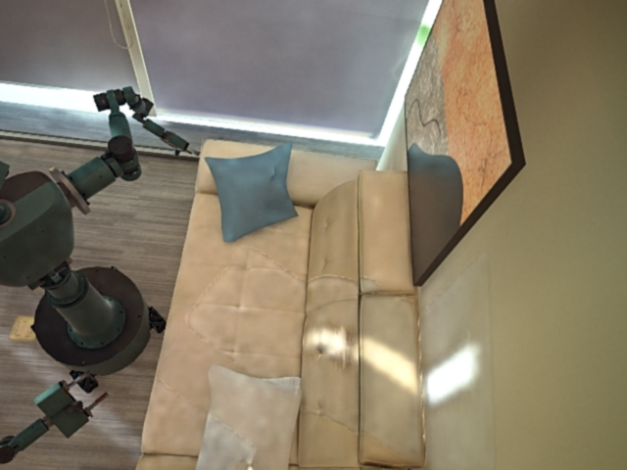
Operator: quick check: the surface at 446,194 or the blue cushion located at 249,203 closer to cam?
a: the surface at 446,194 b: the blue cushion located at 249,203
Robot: a
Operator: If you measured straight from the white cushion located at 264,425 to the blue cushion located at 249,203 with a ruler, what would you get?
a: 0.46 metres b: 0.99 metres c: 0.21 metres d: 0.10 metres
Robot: b
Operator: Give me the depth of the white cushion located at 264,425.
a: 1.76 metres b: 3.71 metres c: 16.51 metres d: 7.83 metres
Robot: a
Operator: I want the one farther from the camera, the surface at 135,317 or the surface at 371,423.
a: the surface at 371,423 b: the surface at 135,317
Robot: b
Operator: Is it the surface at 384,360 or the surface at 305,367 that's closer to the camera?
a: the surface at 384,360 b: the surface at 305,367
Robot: a
